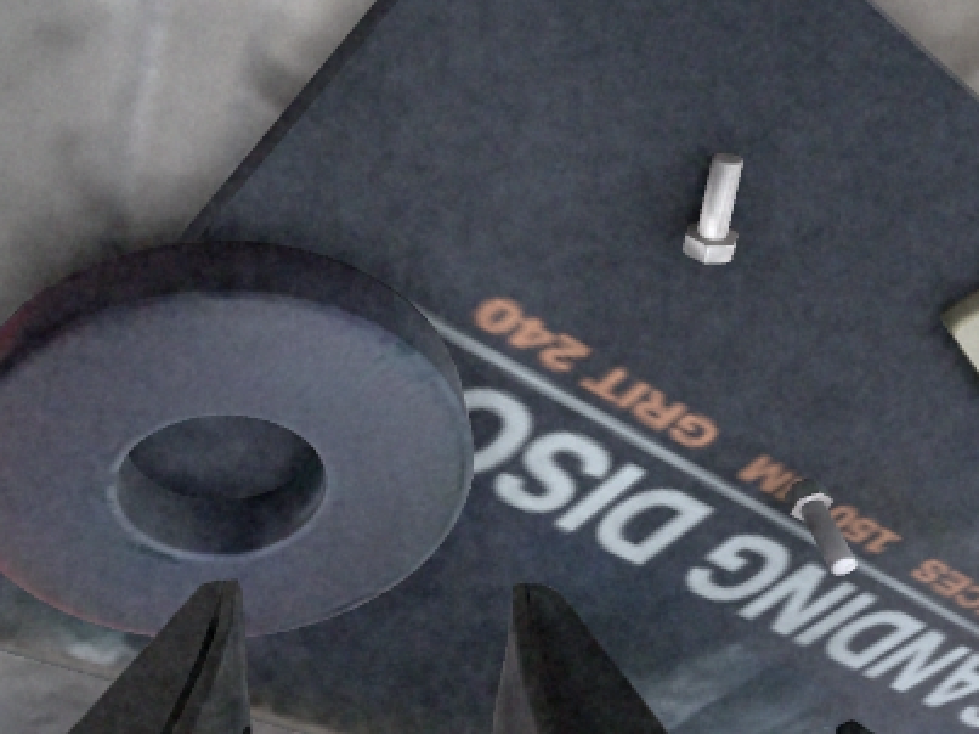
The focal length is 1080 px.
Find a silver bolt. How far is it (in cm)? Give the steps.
Position in the image: (720, 246)
Opposite edges: (703, 262), (738, 156)
Span in pixels = sqrt((738 - 703)**2 + (262 - 156)**2) = 112 px
Real span ~ 2.0 cm
Distance from the camera = focal length * real span / span in pixels = 1080 * 2.0 / 112 = 19.3 cm
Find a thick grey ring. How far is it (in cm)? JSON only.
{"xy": [173, 329], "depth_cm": 18.0}
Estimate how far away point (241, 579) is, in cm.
22.2
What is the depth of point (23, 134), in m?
0.177
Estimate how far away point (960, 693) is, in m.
0.319
